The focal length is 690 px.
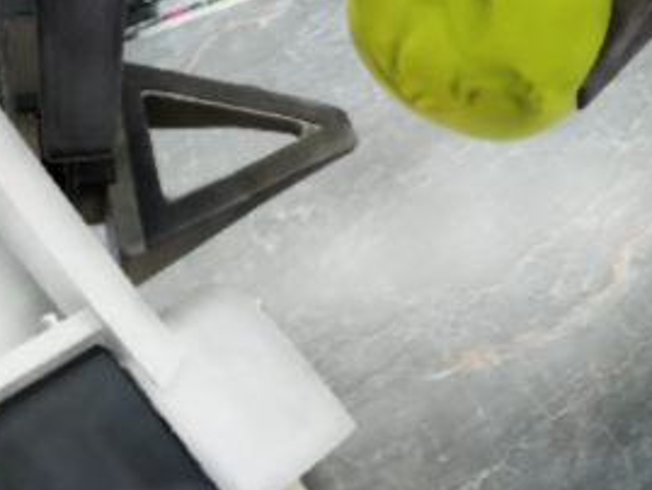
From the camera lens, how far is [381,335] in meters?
0.31

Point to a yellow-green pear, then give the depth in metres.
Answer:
(515, 20), 0.122 metres

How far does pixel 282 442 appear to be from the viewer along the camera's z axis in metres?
0.09

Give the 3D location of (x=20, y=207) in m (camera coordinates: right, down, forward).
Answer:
(-0.041, -0.005, 0.085)

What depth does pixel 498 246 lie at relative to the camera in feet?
1.04

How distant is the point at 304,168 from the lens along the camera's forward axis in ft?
0.61

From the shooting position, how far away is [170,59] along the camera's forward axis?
1.523 feet

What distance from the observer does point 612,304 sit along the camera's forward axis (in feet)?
0.94

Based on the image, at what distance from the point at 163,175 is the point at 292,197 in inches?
3.57

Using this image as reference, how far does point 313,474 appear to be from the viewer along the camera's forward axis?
28.9 cm

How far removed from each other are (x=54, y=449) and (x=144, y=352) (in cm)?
1.7

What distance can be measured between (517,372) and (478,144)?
12.3 cm

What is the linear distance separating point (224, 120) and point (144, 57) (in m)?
0.32

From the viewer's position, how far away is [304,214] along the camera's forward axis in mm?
361

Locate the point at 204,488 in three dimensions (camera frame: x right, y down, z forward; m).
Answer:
(-0.014, 0.030, 0.081)
